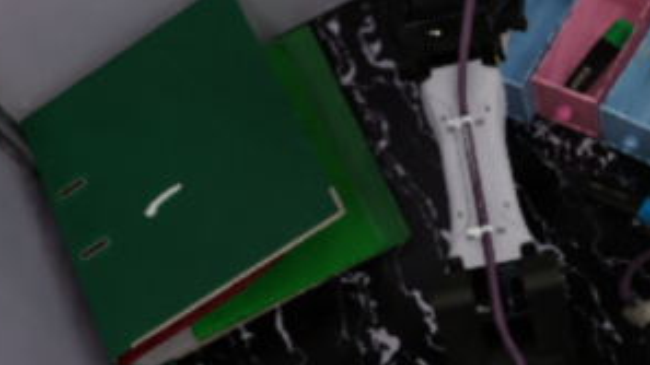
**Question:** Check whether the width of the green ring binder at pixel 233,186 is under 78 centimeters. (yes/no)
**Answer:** Yes

